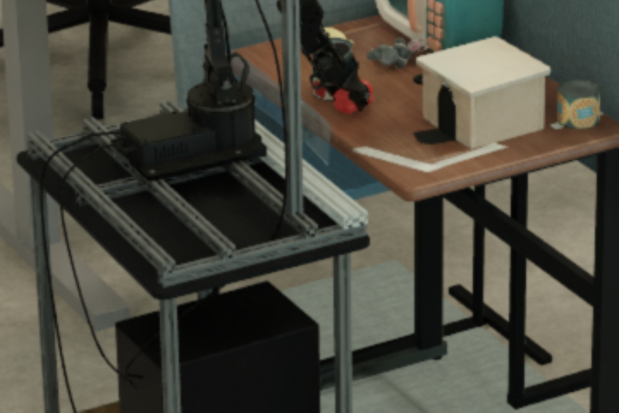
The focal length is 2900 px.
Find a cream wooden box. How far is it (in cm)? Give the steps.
Location: (463, 105)
Edges: (423, 90), (544, 95)
Apparent size = √((544 - 423)² + (95 - 90)²) = 121 px
Physical size ≈ 18.4 cm
Depth = focal length × physical size / apparent size = 2900 × 18.4 / 121 = 441.0 cm
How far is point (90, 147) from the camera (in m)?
4.487
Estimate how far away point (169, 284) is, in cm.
406.3
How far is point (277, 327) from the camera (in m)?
4.258
